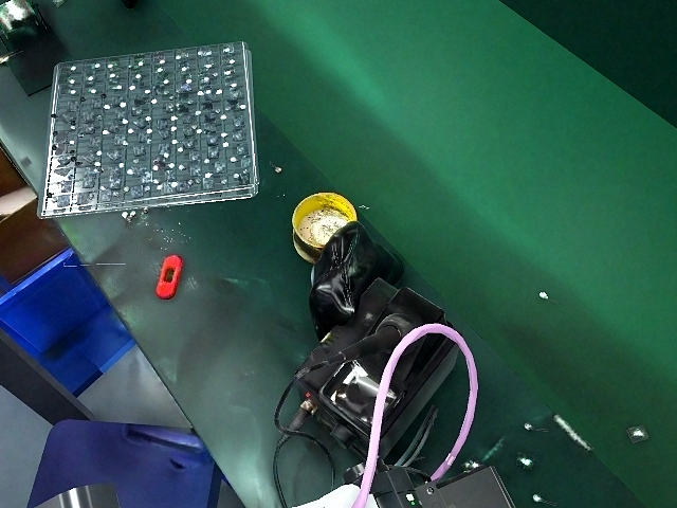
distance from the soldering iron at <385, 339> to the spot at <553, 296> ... 0.314 m
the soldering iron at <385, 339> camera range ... 0.636 m
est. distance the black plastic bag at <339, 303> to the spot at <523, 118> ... 0.452 m
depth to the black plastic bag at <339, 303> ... 0.736 m
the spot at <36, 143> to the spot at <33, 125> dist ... 0.037 m
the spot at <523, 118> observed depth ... 1.007 m
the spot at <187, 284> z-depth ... 0.888 m
